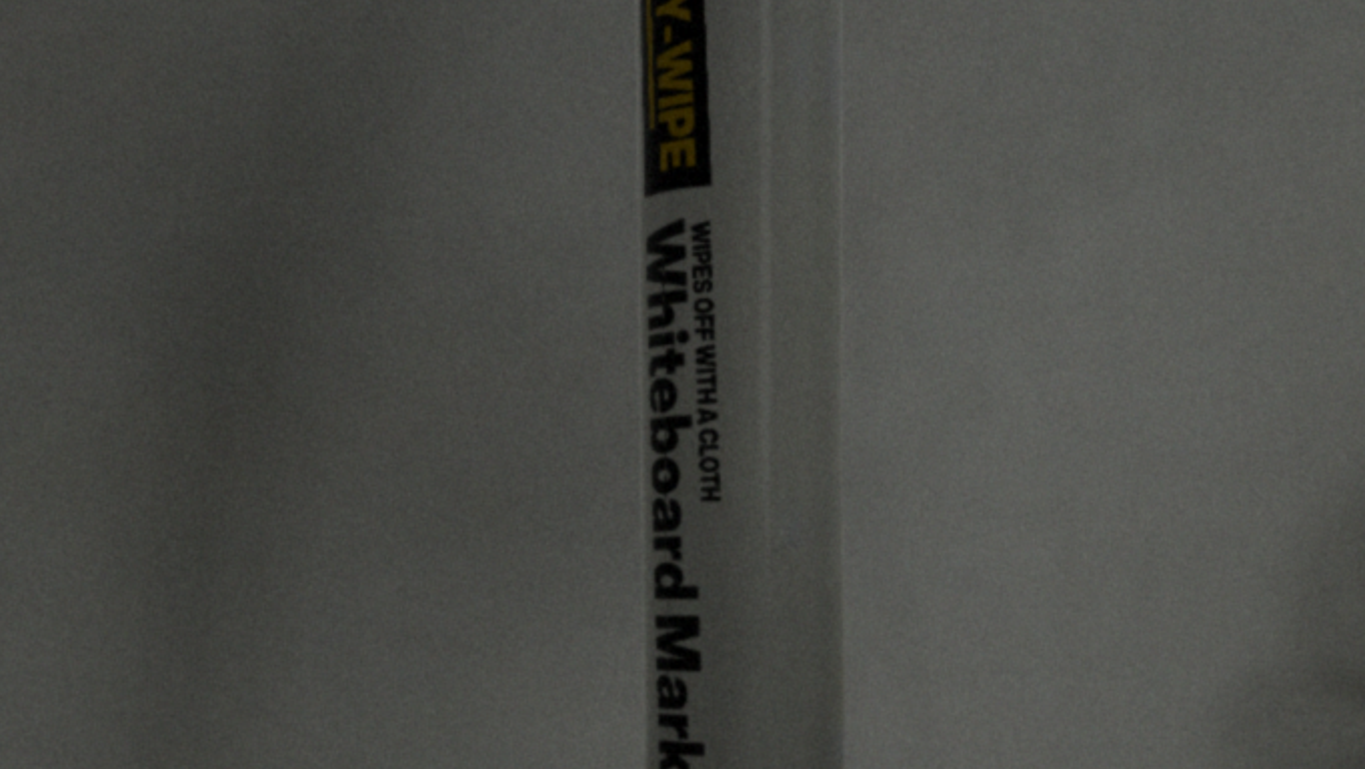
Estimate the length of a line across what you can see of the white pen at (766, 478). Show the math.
True size ~ 1.4 cm
Endpoints: (640, 478), (842, 478)
Size in pixels = 842 - 640 = 202 px
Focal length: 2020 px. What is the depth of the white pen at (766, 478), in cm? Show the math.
Depth = focal length * true size / size in pixels = 2020 * 1.4 / 202 = 14.0 cm
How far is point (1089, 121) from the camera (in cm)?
27.8
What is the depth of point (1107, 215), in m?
0.282
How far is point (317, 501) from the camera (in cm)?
29.5
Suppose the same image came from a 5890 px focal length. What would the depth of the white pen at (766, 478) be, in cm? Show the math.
Depth = focal length * true size / size in pixels = 5890 * 1.4 / 202 = 40.8 cm
